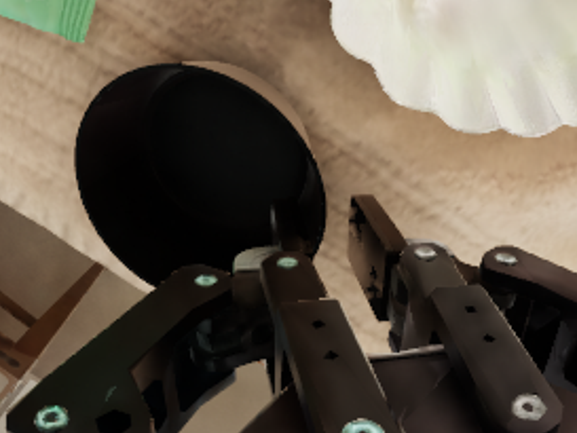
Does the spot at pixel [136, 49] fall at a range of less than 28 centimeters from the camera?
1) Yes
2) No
1
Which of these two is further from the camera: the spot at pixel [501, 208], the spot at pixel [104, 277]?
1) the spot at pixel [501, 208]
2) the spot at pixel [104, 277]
2
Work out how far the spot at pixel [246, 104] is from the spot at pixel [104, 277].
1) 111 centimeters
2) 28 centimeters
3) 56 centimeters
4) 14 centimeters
1
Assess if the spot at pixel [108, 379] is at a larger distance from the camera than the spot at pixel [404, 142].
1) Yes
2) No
2
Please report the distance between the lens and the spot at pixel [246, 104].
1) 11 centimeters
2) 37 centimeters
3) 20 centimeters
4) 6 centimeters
3
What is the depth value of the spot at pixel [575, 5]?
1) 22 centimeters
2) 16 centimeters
2
